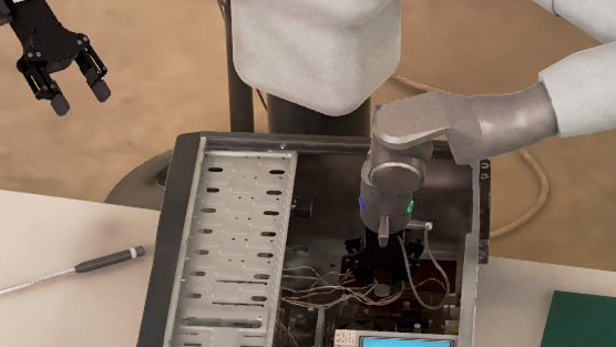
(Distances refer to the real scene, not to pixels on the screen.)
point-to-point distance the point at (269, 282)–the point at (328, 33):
0.36m
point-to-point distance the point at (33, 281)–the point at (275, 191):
0.31m
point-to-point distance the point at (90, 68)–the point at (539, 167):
1.68m
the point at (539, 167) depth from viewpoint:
4.52m
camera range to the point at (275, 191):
3.16m
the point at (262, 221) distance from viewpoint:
3.01m
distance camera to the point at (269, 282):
2.92m
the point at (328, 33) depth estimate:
3.14m
